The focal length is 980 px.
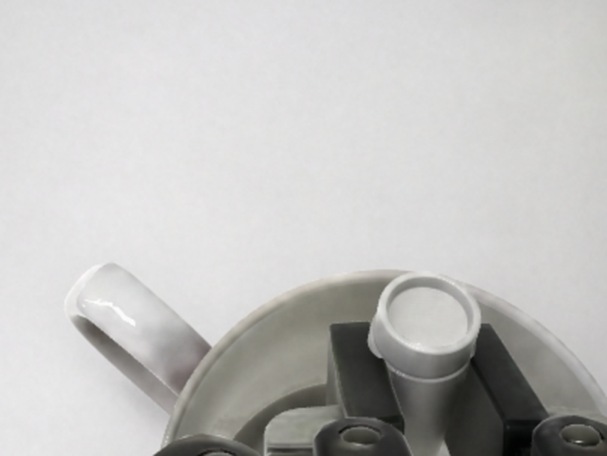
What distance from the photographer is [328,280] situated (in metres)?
0.200

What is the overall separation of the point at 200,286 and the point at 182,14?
96 millimetres

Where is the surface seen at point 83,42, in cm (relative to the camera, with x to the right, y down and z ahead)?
(-7.3, -6.1, 32.3)

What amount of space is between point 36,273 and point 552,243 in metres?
0.158

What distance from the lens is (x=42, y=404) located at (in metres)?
0.279

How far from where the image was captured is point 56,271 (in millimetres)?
294

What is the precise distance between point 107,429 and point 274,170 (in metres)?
0.095

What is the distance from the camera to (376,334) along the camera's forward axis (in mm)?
153

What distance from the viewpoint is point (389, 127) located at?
318 millimetres

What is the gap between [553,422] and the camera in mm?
130

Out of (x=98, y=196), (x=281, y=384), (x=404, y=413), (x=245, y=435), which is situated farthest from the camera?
(x=98, y=196)

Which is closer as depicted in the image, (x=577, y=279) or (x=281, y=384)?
(x=281, y=384)

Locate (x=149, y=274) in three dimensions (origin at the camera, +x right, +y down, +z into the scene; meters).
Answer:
(-0.047, 0.014, 0.295)

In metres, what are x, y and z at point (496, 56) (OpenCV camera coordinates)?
(0.064, -0.057, 0.330)

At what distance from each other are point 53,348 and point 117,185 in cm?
5.5

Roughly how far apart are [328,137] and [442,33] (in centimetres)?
5.5

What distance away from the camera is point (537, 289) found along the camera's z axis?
0.301 meters

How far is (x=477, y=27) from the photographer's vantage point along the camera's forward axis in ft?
1.096

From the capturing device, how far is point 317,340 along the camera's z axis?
22.3cm

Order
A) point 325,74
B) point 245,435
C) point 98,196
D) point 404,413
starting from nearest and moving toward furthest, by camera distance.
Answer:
point 404,413, point 245,435, point 98,196, point 325,74

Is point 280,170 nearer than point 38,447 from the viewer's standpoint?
No

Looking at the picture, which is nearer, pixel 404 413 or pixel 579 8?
pixel 404 413

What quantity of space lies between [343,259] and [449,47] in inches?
3.31
